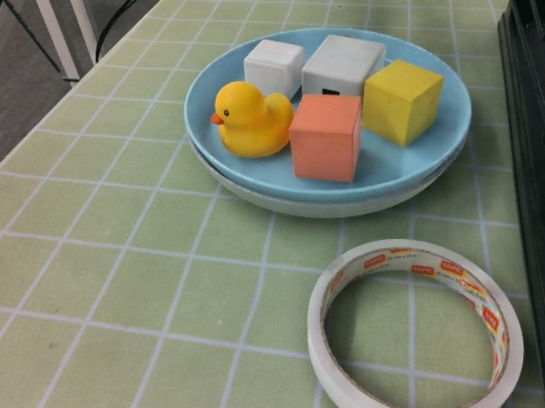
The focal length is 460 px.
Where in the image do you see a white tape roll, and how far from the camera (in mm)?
(423, 258), 225 mm

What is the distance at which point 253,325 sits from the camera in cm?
22.1

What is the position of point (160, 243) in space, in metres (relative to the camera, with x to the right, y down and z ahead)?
(-0.064, 0.022, 0.261)

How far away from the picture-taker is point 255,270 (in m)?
0.243

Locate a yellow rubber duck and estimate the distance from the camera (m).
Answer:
(237, 111), 0.262 m

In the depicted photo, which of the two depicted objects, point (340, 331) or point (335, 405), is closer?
point (335, 405)

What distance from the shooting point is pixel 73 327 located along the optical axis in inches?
8.93

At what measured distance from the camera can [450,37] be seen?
0.405m

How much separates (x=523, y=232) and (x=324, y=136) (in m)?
0.118

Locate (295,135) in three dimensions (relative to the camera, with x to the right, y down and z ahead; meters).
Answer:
(0.013, -0.037, 0.247)

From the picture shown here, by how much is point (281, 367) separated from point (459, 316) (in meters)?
0.089

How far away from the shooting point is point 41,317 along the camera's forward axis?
9.13 inches

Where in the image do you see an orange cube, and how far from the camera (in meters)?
[323, 138], 0.244 meters

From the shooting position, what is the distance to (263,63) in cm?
30.8

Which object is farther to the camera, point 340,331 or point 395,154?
point 395,154

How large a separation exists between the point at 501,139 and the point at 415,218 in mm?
99

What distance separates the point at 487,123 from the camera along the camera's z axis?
1.042ft

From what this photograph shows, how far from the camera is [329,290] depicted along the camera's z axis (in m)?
0.213

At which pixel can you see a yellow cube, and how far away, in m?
(396, 103), 0.266 m

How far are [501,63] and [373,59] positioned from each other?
0.139 metres
